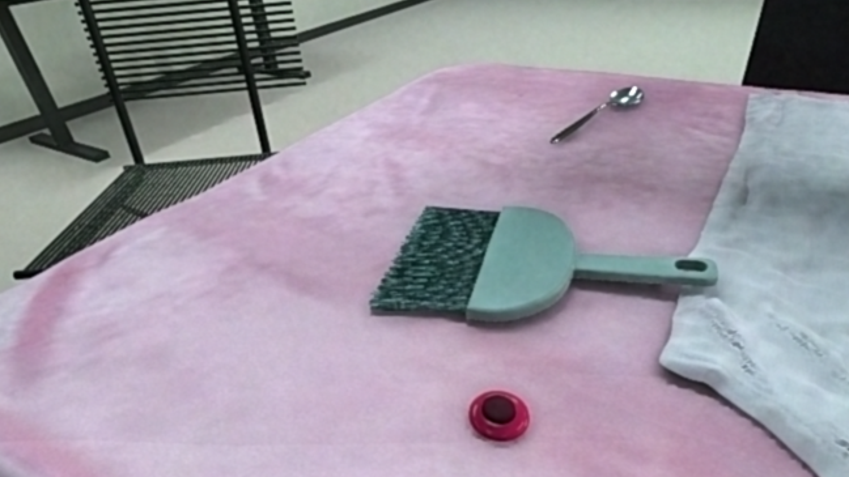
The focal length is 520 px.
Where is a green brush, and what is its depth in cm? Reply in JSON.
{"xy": [450, 258], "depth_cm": 33.4}
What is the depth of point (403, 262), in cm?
33.6
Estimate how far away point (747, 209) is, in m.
0.359
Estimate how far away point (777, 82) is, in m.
0.682
